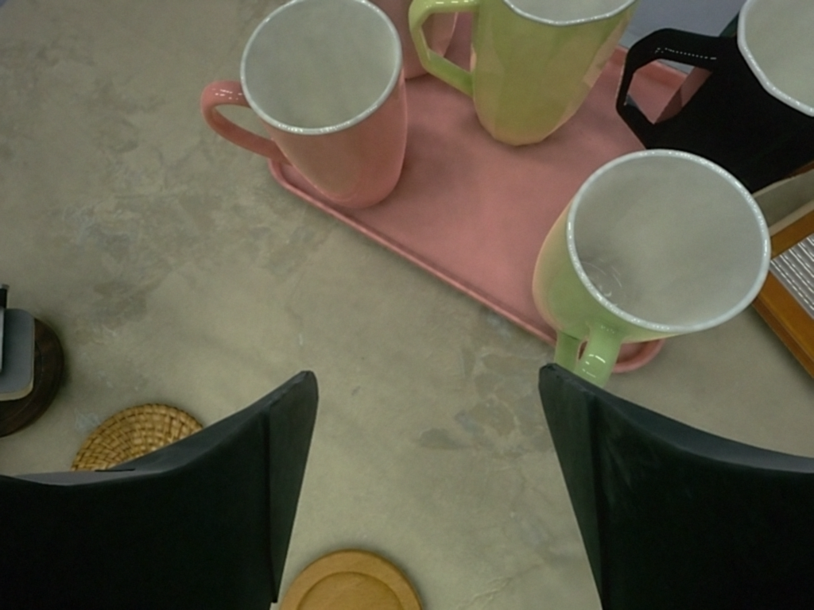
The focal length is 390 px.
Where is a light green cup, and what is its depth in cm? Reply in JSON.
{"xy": [659, 242], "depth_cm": 21.9}
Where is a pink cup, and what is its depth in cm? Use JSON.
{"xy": [343, 110], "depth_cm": 27.3}
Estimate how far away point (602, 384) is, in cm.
16.7
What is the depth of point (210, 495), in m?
0.083
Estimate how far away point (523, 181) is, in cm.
28.2
